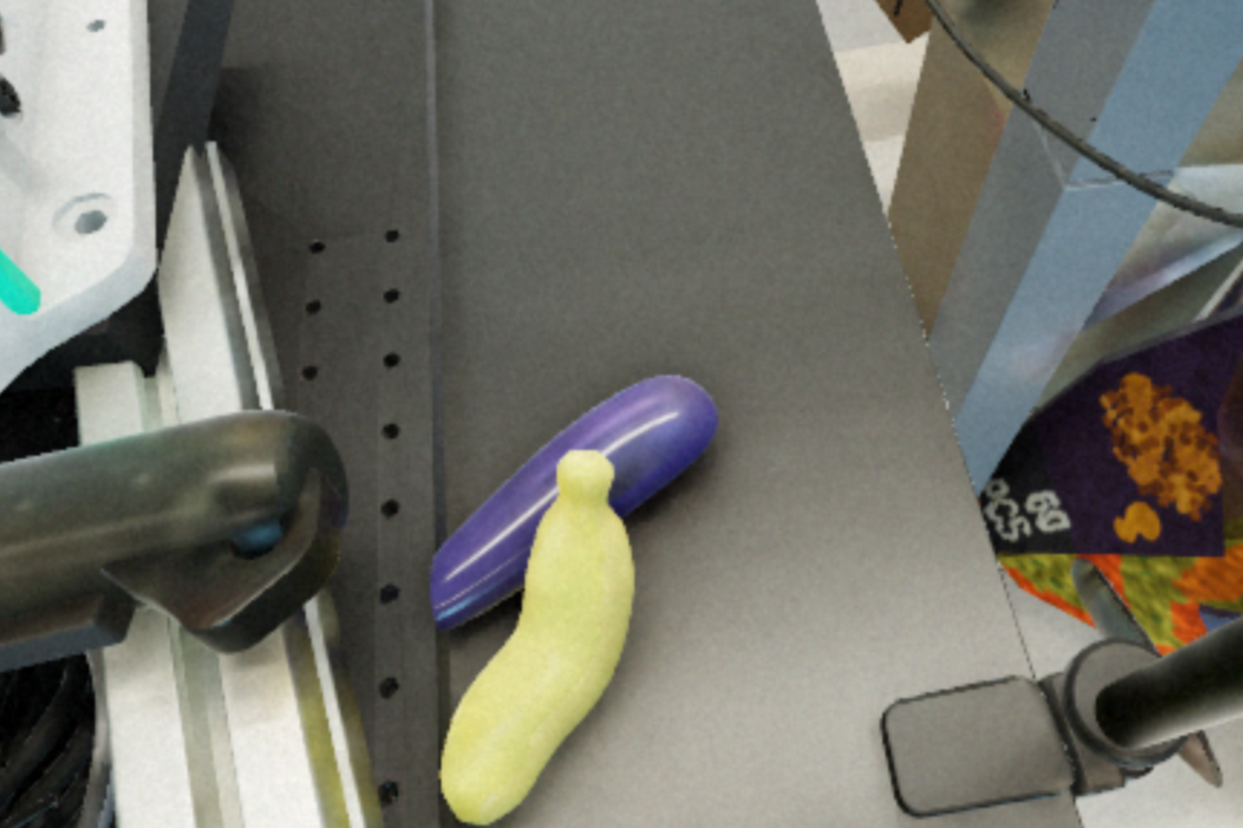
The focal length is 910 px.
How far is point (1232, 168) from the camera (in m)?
0.740
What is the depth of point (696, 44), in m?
0.376
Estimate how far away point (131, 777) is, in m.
0.190
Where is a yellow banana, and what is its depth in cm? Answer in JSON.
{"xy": [483, 742], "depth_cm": 21.3}
